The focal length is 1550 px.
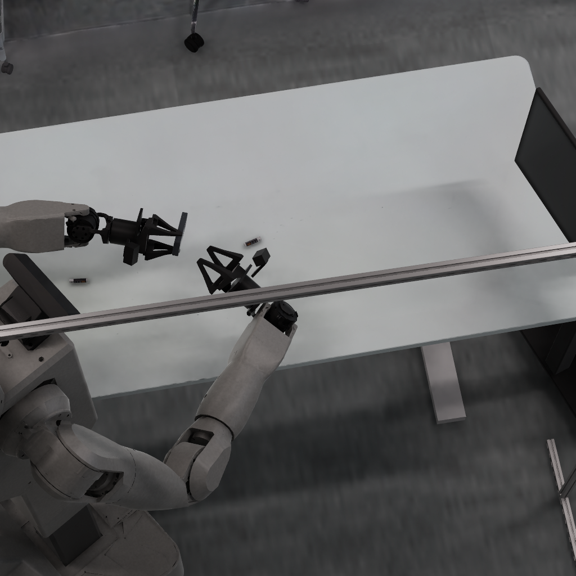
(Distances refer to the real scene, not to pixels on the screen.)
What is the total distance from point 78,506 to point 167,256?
2.027ft

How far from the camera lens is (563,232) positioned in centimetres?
352.6

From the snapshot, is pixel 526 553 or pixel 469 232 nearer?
pixel 469 232

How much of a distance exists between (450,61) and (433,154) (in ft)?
3.718

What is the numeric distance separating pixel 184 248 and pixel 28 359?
917 mm

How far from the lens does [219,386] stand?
10.806 feet

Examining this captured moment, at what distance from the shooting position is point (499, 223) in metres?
3.701

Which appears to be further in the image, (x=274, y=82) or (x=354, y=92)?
(x=274, y=82)

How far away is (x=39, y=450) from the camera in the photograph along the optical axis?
2.813m

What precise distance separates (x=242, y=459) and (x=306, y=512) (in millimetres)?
231

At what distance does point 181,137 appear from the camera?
378.6cm

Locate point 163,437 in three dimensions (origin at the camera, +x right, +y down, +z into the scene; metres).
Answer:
(-0.347, 0.417, 4.328)

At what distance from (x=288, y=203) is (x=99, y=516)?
3.170 ft

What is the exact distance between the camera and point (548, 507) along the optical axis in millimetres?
4259

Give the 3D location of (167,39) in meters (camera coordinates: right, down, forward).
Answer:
(-0.376, -0.780, 4.850)

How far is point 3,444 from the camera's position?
111.65 inches

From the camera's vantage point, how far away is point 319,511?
13.933 feet

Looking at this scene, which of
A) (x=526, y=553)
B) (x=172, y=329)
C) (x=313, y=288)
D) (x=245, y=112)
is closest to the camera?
(x=313, y=288)

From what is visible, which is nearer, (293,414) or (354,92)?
(354,92)

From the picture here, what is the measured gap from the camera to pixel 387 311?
11.833 ft

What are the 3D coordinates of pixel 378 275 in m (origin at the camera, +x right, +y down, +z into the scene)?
(0.156, -0.021, 2.660)

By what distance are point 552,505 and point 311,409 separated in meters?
0.717

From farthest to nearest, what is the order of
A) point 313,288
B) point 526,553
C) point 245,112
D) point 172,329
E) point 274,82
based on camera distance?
point 274,82 → point 526,553 → point 245,112 → point 172,329 → point 313,288
